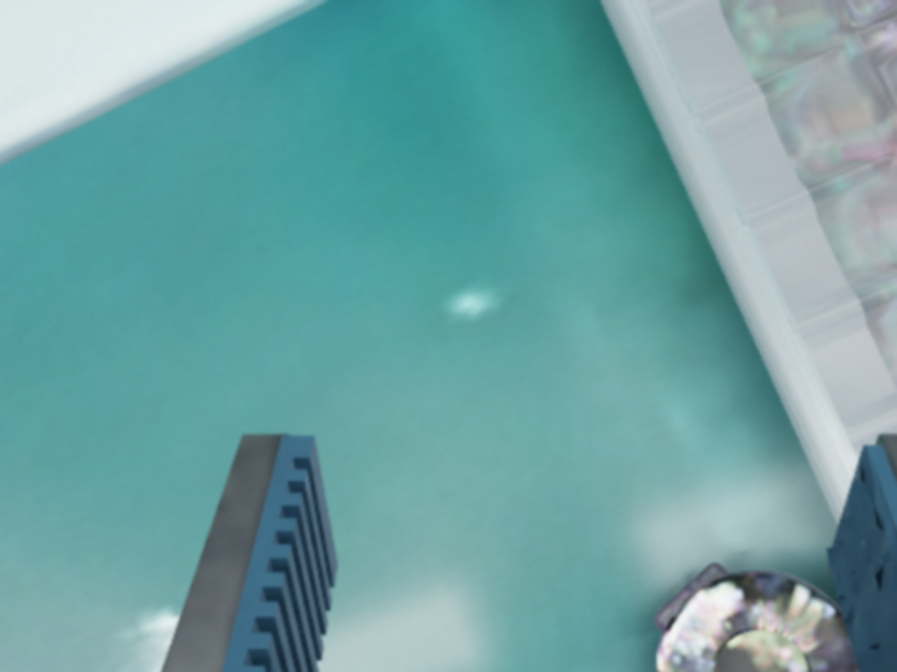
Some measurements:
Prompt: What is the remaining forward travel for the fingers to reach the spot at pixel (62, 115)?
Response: ~15.7cm.

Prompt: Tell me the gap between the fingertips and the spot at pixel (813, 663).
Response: ~10.7cm.

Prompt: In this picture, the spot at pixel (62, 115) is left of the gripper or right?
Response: Left.

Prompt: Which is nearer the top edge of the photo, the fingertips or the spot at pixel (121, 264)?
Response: The spot at pixel (121, 264).

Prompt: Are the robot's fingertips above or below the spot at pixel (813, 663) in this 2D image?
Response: Above.

